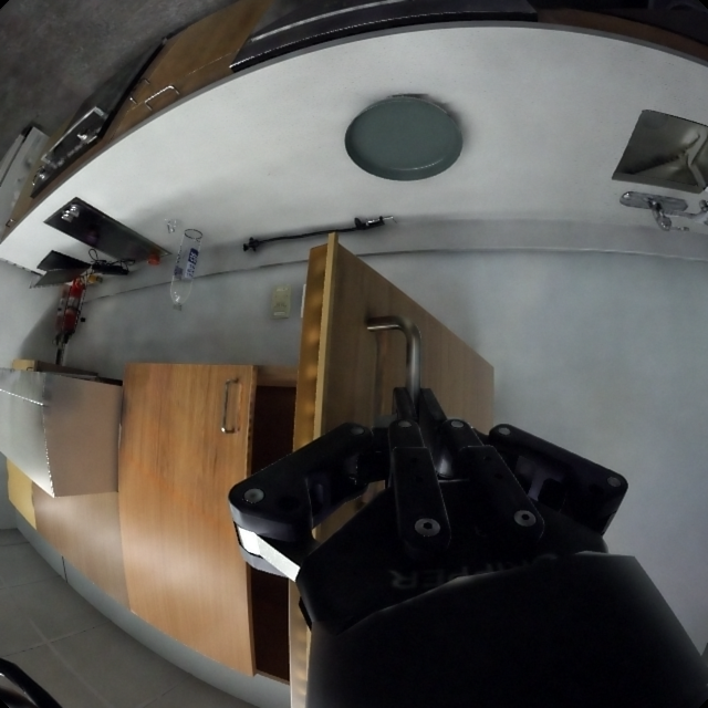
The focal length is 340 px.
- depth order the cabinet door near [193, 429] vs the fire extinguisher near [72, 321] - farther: fire extinguisher
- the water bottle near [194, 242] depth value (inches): 40.7
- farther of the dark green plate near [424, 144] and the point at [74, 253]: point at [74, 253]
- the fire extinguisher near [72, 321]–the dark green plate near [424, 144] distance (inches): 71.8
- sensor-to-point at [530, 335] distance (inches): 32.9
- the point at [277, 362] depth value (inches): 41.1
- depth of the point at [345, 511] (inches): 6.3
